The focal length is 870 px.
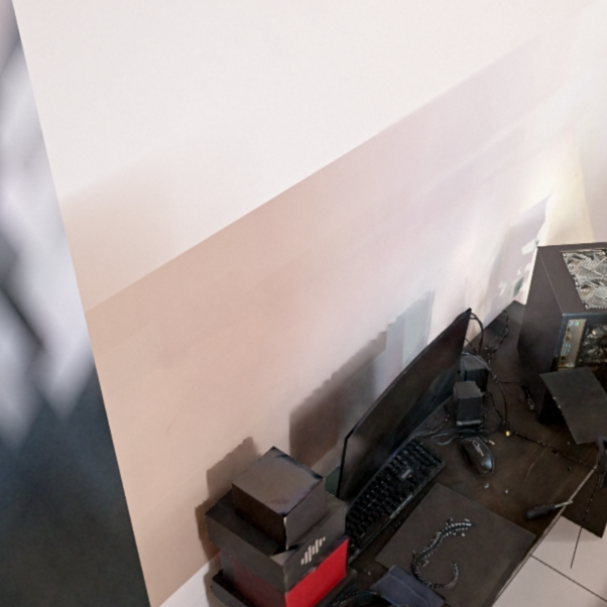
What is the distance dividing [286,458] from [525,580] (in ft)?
4.75

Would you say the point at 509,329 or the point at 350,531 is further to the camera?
the point at 509,329

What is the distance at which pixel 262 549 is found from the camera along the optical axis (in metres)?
1.73

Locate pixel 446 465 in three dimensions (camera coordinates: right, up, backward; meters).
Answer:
(0.372, -0.423, -2.267)

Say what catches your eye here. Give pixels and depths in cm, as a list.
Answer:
- black box [285, 500]: 169.4 cm
- black monitor [386, 435]: 204.7 cm
- dark grey panel [570, 392]: 205.3 cm

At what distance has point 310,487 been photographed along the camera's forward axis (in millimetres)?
1719

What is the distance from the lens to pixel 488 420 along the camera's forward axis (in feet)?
7.83

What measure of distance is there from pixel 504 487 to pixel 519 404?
30.8 centimetres

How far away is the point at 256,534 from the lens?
1.75m

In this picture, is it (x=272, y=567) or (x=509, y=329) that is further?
(x=509, y=329)

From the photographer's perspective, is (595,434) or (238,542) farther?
(595,434)

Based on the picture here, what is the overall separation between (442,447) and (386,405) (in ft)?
1.46

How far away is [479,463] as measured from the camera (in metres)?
2.24

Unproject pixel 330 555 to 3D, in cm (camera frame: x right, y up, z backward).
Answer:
(5.6, -52.8, -182.5)

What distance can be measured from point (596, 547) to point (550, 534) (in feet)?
0.51

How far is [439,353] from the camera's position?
209.0 centimetres

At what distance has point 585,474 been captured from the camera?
7.330ft

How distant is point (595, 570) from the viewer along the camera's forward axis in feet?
9.44
